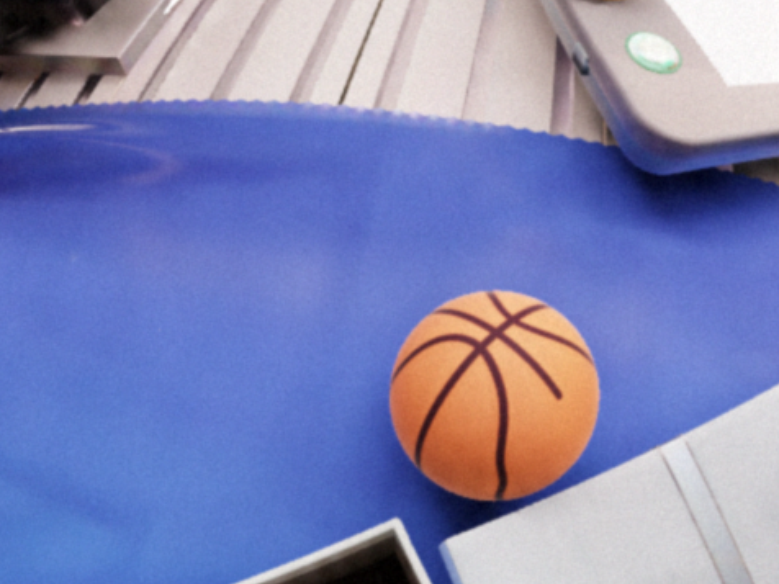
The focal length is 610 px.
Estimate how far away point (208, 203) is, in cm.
24.0
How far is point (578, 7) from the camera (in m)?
0.229
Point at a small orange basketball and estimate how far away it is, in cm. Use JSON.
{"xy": [524, 422], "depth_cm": 14.4}
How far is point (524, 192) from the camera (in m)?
0.238
